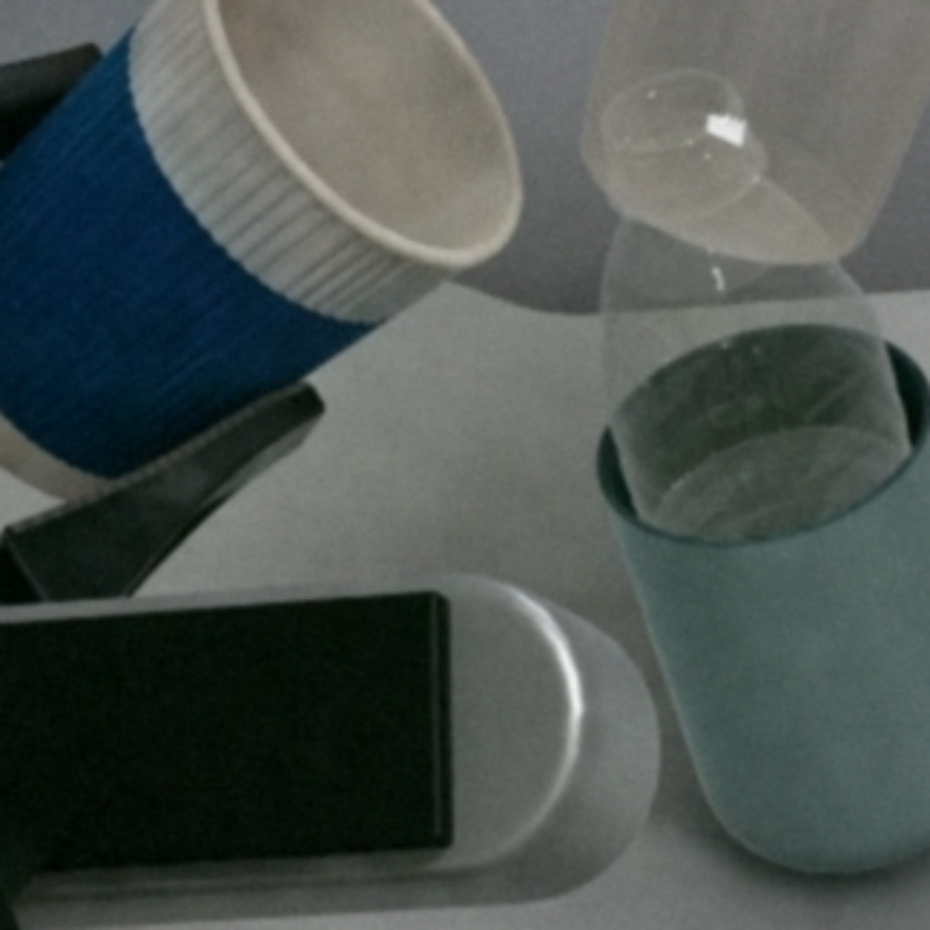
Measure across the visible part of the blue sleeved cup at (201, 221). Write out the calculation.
True size ≈ 6.3 cm
Endpoints: (72, 92), (335, 355)
Size in the image = sqrt((335 - 72)^2 + (355 - 92)^2) = 372 px
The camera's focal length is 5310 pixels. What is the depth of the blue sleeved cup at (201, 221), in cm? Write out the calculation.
Distance = focal length * true size / size in the image = 5310 * 6.3 / 372 = 89.9 cm
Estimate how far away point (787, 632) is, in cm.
108.9
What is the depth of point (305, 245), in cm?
87.7
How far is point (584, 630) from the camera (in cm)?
50.3
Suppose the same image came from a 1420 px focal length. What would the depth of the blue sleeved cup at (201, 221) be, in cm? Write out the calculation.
Distance = focal length * true size / size in the image = 1420 * 6.3 / 372 = 24.0 cm
